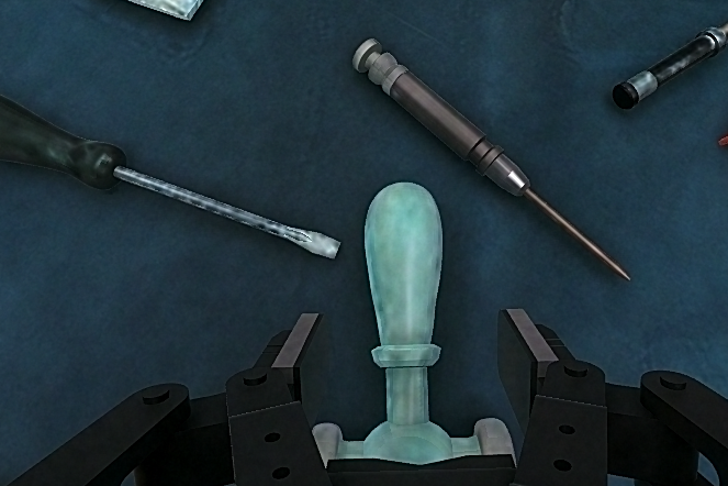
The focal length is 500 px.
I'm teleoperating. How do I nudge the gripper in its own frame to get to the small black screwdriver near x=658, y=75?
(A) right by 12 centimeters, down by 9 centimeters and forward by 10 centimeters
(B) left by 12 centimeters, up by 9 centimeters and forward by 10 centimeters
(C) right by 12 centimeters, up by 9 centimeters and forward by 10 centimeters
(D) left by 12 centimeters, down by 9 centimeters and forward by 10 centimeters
(C)
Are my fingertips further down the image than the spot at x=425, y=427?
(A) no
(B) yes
(A)
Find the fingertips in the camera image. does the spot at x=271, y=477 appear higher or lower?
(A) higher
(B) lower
(B)
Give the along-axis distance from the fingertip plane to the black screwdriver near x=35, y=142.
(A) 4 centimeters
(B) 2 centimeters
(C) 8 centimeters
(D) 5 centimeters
(C)
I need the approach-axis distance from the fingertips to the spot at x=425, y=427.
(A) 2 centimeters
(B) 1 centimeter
(A)
